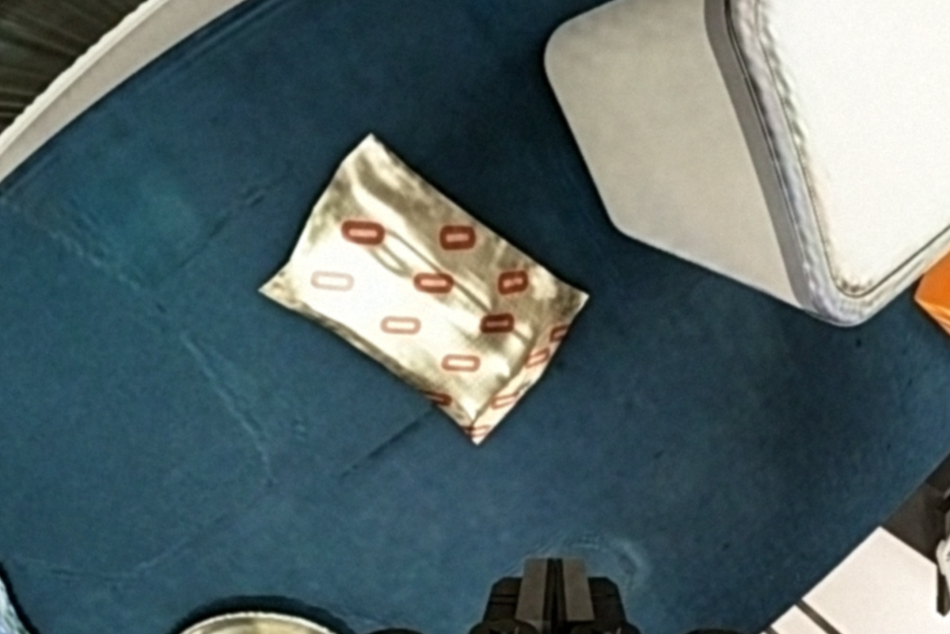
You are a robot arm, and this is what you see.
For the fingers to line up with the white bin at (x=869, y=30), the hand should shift 10.8 centimeters right.
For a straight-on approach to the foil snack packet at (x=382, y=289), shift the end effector 8.4 centimeters left and 8.0 centimeters up.
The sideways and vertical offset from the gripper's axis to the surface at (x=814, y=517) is 21.8 centimeters right and 10.1 centimeters down.
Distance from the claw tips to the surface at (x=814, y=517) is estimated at 43.9 centimeters.
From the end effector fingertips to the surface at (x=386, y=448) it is 22.9 centimeters.
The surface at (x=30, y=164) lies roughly 30.5 centimeters from the fingertips.
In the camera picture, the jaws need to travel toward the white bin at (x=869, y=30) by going up.
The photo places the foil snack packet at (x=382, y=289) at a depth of 31.4 centimeters.
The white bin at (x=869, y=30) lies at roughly 19.2 centimeters from the camera.
